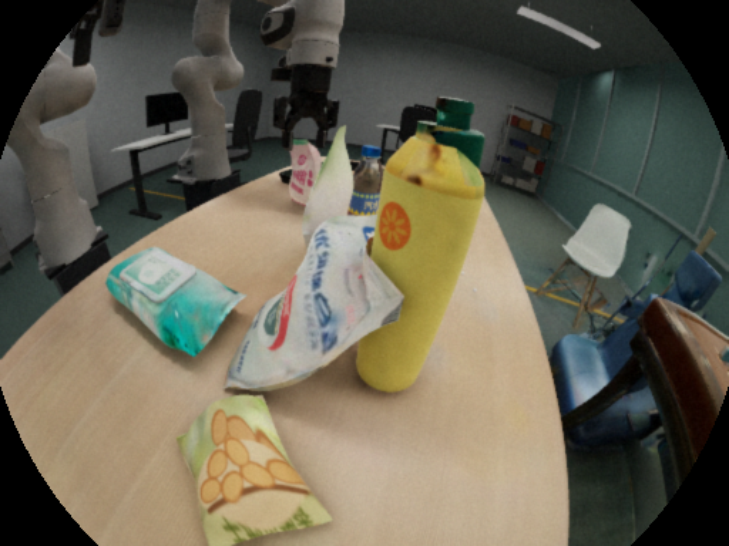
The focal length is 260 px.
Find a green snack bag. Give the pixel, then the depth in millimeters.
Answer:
(232, 441), 131 millimeters

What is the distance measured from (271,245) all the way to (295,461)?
0.327 meters

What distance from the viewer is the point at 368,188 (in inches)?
16.20

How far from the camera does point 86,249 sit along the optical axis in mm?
310

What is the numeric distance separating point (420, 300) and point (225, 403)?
0.152 m

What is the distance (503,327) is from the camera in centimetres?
31.3

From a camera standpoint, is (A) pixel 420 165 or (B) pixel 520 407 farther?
(B) pixel 520 407

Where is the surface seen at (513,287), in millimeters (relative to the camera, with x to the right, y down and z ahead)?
(252, 25, 396)

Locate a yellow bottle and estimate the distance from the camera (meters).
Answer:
[429,182], 0.121 meters

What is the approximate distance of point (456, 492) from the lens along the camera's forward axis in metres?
0.147

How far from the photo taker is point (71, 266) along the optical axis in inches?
10.94

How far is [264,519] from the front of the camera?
0.340 feet

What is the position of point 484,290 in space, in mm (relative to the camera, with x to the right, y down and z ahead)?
(187, 28, 378)

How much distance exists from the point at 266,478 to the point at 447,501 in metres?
0.136

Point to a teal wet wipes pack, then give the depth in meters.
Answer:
(170, 295), 0.211 meters

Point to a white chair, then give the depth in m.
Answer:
(593, 272), 1.214 m

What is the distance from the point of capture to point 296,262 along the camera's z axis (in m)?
0.377

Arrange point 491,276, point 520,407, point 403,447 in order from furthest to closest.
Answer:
point 491,276 → point 520,407 → point 403,447

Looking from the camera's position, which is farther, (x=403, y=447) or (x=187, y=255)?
(x=187, y=255)

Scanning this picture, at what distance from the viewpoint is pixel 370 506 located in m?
0.137

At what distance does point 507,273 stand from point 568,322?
1.614 m
